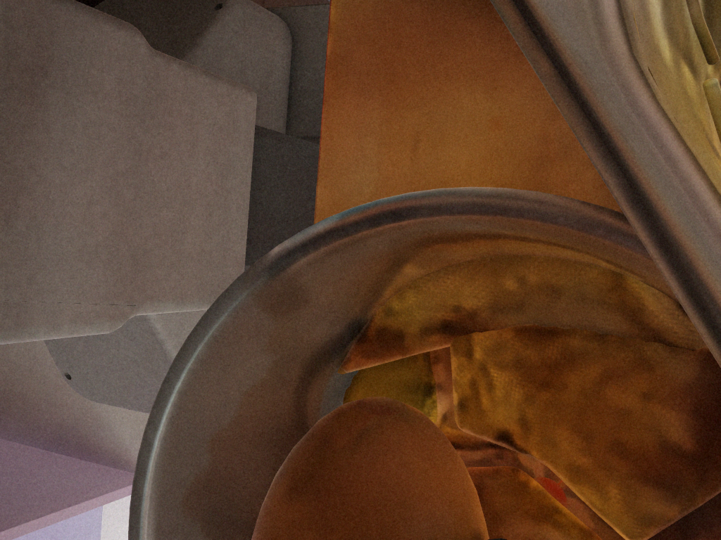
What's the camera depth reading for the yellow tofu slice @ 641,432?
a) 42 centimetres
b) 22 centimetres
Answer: b
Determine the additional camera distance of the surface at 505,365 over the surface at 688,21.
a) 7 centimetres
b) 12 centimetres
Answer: a
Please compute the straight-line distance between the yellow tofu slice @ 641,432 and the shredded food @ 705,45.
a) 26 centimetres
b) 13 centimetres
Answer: b
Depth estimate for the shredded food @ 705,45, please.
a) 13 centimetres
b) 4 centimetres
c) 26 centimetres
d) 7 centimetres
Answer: a
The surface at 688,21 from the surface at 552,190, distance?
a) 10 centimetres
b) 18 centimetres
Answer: a
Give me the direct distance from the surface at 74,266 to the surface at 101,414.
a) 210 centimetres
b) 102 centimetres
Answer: b
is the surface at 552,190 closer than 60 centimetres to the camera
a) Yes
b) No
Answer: a
